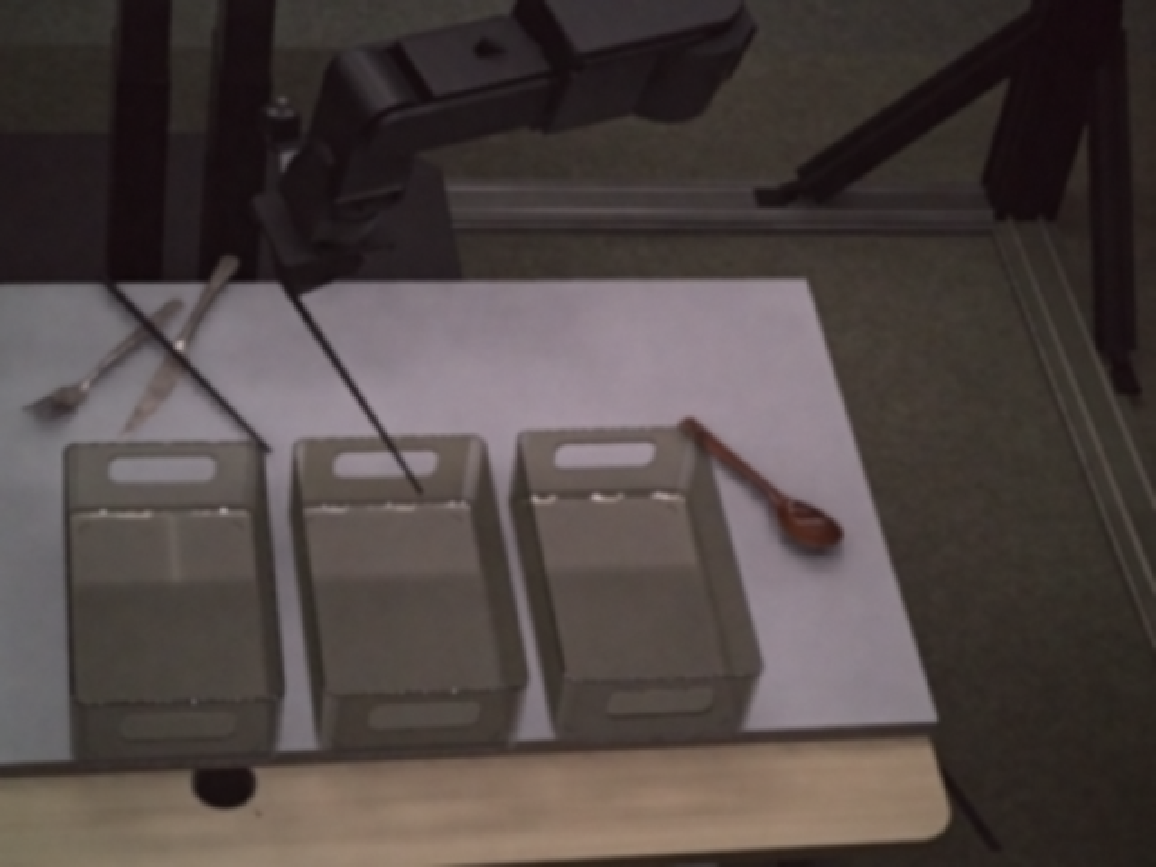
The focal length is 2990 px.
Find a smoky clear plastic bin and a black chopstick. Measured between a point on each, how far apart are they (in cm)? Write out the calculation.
Smoky clear plastic bin: pixel (371, 571), depth ≈ 233.1 cm
Black chopstick: pixel (369, 414), depth ≈ 228.7 cm
Offset in the image plane ≈ 12.2 cm
Depth offset = 233.1 - 228.7 = 4.4 cm
Total distance = √(offset in the image plane² + depth offset²) = √(12.2² + 4.4²) = 13.0 cm
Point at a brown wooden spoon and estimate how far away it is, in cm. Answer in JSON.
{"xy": [819, 524], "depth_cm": 242.5}
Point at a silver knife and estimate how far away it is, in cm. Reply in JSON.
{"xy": [163, 382], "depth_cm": 244.7}
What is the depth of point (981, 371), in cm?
354.3
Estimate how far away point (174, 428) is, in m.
2.42
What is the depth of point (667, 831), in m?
2.22
